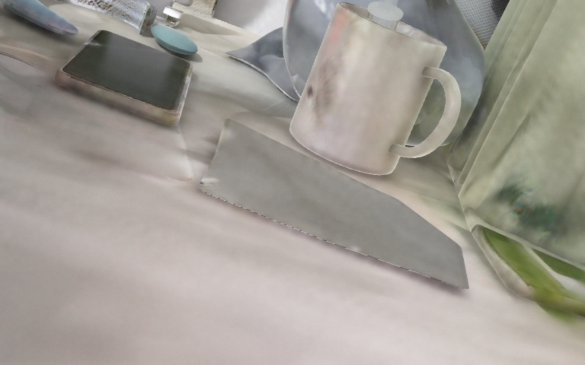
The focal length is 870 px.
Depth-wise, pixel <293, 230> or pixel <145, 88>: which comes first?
Pixel <293, 230>
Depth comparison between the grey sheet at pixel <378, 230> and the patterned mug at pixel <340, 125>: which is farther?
The patterned mug
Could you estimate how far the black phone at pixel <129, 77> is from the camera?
23.2 inches
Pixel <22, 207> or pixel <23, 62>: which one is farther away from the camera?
Pixel <23, 62>
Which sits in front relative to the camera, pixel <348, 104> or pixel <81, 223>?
Pixel <81, 223>
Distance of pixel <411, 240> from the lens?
20.4 inches
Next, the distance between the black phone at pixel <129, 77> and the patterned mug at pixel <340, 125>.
5.9 inches
